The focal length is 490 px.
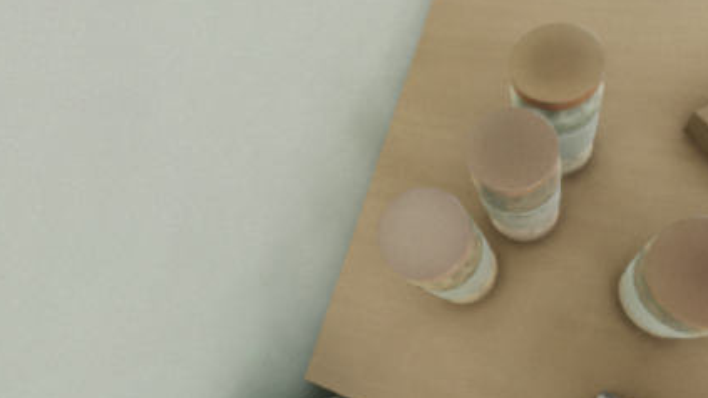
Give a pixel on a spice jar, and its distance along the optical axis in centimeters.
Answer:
(529,147), 23.1 centimeters

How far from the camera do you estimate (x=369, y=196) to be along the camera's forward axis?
15.16 inches

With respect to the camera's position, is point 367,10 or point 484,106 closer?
point 367,10

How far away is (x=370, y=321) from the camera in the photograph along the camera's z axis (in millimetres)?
359

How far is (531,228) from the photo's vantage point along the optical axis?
0.297 m

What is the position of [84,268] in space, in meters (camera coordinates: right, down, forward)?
(-0.096, 0.024, 0.180)

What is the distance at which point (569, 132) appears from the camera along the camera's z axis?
0.266 m

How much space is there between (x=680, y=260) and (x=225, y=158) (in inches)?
7.98

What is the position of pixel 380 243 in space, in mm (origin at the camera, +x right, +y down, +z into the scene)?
(13, 21, 245)

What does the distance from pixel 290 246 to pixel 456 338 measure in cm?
12.8

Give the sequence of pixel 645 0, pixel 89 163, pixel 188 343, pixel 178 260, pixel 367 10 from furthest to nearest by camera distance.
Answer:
pixel 645 0 > pixel 367 10 > pixel 188 343 > pixel 178 260 > pixel 89 163

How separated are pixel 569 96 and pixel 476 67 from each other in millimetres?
160

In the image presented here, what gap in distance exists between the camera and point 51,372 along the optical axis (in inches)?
7.09

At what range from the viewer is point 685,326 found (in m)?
0.218

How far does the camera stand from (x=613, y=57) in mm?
345

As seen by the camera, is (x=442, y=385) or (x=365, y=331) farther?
(x=365, y=331)

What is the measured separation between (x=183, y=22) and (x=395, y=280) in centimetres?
23.4

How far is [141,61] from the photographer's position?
17.7cm
